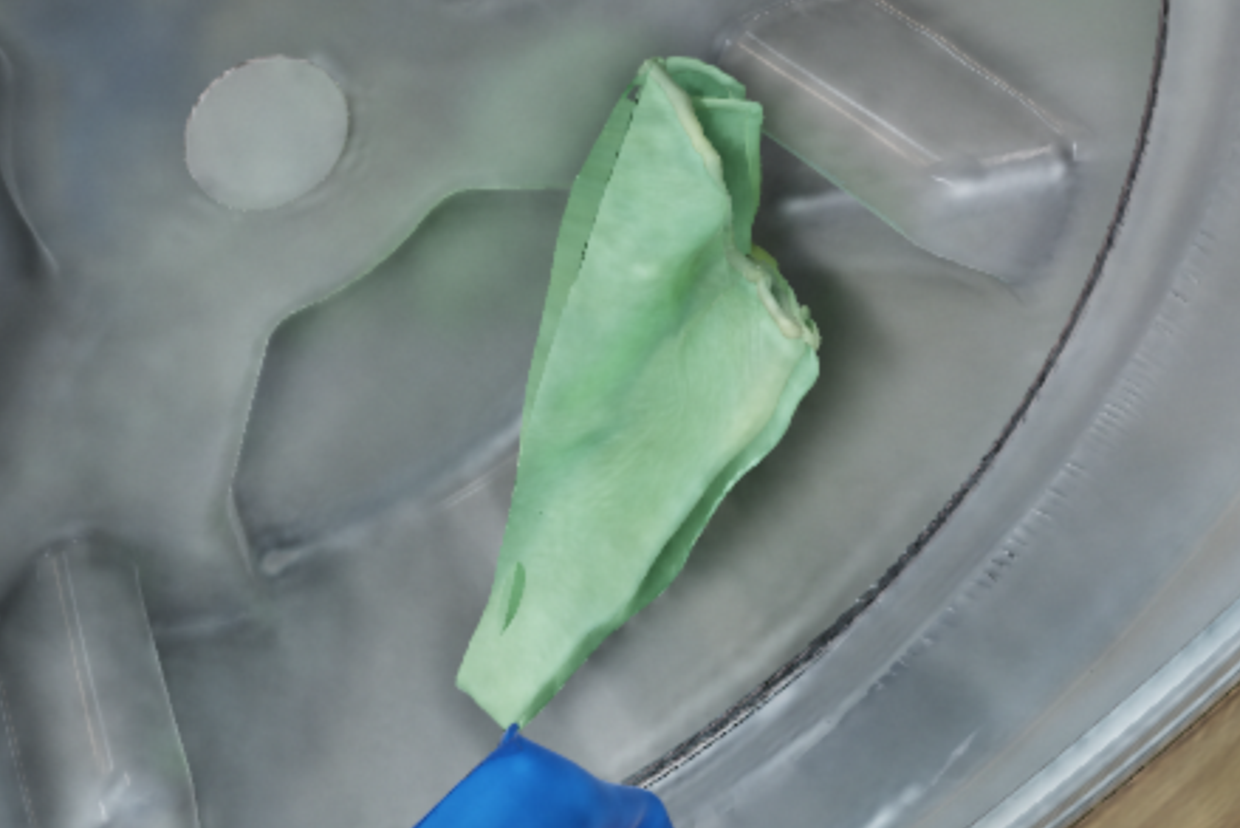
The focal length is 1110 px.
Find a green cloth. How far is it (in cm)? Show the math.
Pixel: (704, 399)
Endpoints: (614, 629), (738, 82)
Size in the image = sqrt((738 - 614)^2 + (629 - 82)^2) = 561 px
Actual size ≈ 9.6 cm
Depth = focal length * actual size / size in the image = 1110 * 9.6 / 561 = 19.0 cm
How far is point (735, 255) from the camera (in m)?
0.18
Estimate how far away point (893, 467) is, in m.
0.20
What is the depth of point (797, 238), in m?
0.22
